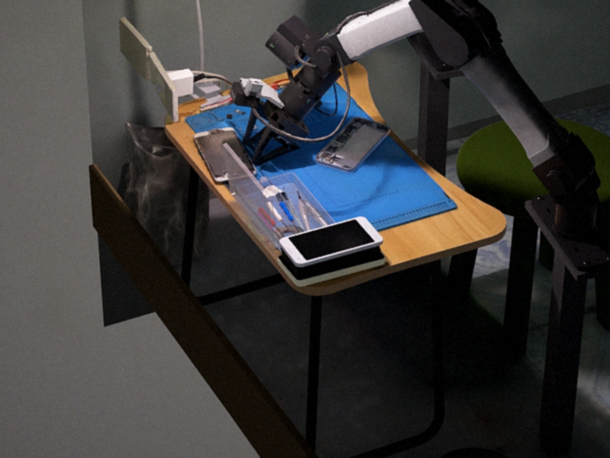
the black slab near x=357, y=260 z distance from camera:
3.38 m.
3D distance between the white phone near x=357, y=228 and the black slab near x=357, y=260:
0.06 m.
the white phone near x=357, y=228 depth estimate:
3.41 m.
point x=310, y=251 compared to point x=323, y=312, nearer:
Point x=310, y=251.
